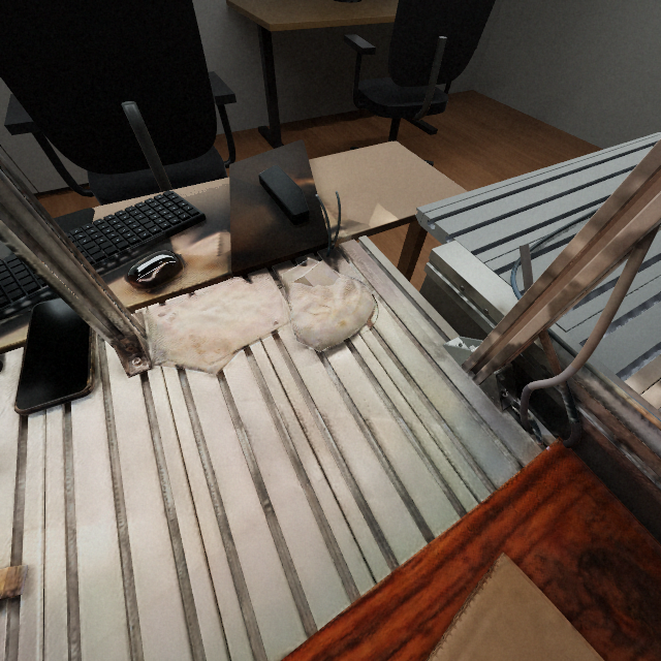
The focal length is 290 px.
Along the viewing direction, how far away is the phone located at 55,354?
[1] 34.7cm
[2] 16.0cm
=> [1]
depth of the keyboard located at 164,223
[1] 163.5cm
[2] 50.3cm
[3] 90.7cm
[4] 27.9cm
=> [2]
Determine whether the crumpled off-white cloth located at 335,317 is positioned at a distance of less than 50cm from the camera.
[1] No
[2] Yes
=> [2]
